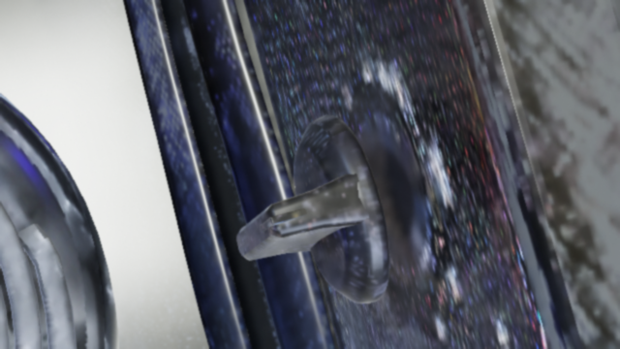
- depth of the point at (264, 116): 76.0 centimeters
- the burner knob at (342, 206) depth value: 53.0 centimeters
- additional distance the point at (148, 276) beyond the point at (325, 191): 23.8 centimeters
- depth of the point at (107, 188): 77.1 centimeters
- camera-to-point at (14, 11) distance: 77.5 centimeters
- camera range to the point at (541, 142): 48.7 centimeters
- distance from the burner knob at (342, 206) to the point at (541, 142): 6.0 centimeters
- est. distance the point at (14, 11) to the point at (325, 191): 27.1 centimeters
